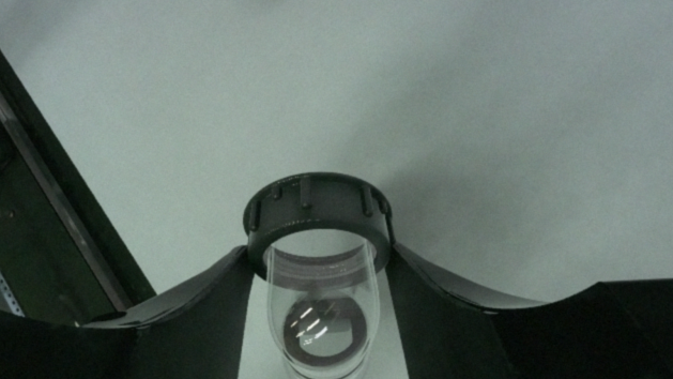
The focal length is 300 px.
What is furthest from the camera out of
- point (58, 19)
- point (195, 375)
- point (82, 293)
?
point (58, 19)

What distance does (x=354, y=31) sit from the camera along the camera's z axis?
0.860 feet

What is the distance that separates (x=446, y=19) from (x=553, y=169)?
0.461ft

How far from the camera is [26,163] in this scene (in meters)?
0.34

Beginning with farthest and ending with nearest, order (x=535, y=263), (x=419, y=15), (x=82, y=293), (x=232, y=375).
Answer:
(x=82, y=293)
(x=419, y=15)
(x=535, y=263)
(x=232, y=375)

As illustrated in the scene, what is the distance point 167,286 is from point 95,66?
9.51 inches

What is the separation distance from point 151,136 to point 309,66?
17.4 cm

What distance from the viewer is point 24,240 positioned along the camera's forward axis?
0.34 m

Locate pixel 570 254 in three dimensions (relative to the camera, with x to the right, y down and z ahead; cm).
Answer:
(17.0, 4.7, 21.8)

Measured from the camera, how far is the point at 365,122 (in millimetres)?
257

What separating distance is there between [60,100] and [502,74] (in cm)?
43.7

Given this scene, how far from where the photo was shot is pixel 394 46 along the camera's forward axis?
0.25m

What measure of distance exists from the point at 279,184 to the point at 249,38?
22.3cm

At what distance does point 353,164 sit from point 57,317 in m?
0.36

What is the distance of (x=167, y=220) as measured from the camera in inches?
11.68

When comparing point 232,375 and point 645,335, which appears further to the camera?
point 232,375

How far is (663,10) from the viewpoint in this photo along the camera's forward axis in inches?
8.42

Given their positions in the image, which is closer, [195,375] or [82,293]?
[195,375]

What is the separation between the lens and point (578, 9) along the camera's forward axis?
0.23 m

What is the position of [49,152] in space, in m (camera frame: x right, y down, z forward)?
(-0.339, -0.043, 0.359)

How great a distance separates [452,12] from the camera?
0.24 metres

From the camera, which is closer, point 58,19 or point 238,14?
point 238,14

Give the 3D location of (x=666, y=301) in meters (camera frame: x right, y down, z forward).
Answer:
(0.038, 0.013, 0.035)
